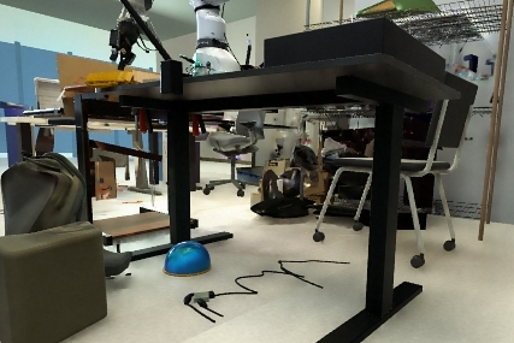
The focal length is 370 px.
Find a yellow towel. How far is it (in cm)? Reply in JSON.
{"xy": [96, 78], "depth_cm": 131.0}
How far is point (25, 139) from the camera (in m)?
2.556
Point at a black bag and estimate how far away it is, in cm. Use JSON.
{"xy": [269, 206], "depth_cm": 235.0}
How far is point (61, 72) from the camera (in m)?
1.755
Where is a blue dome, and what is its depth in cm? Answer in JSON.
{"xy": [184, 256], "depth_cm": 138.1}
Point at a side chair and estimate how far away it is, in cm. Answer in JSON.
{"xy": [450, 116], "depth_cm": 156.5}
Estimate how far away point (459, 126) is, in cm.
167.5
